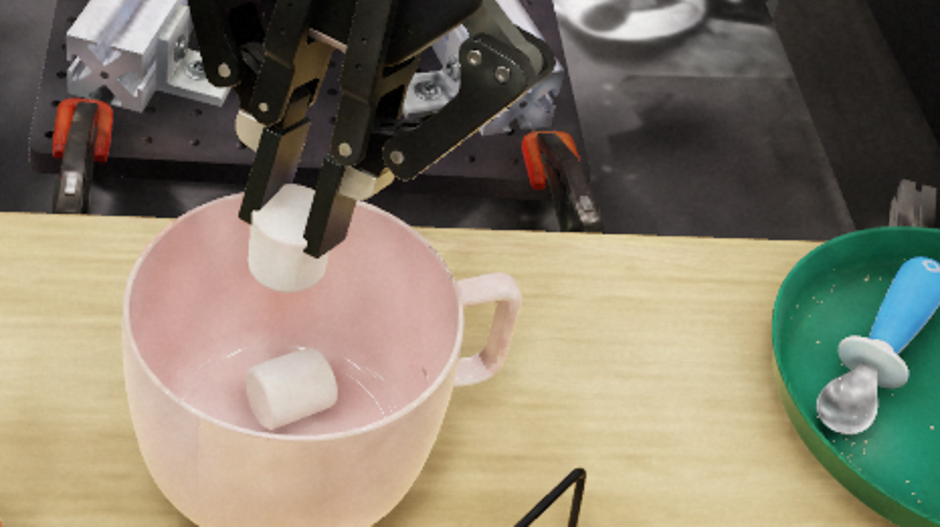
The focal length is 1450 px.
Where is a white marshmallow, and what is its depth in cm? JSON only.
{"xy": [279, 271], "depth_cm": 49.9}
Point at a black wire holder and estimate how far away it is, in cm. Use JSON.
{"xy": [575, 513], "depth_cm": 55.8}
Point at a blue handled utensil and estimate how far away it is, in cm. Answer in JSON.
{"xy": [894, 324], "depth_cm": 66.0}
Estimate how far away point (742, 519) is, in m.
0.596
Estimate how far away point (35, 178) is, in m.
0.764
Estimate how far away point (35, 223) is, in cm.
67.5
